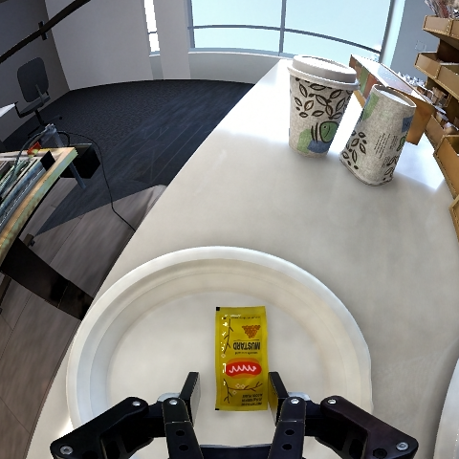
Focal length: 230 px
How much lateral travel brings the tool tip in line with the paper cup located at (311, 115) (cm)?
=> right by 9.2
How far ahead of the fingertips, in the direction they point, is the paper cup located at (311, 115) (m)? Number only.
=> 0.061
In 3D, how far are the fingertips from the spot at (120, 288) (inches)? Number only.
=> 4.3
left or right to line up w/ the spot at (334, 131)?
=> right
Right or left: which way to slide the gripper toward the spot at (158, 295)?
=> left
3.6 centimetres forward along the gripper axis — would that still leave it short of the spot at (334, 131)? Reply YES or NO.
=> YES.
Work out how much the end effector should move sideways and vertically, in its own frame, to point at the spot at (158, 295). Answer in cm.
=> left by 5.9, up by 5.9
